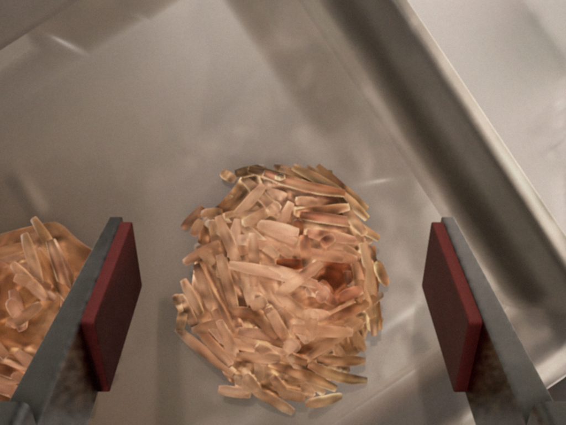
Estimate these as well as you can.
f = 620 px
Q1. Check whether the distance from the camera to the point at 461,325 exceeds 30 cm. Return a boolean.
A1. False

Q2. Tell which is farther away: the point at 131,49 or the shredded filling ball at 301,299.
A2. The point at 131,49

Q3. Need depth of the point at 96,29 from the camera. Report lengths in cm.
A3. 23.0 cm

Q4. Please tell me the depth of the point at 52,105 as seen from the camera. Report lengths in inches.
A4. 9.0 in

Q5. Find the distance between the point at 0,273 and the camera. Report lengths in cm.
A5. 20.3 cm

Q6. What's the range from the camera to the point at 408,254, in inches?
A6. 8.9 in

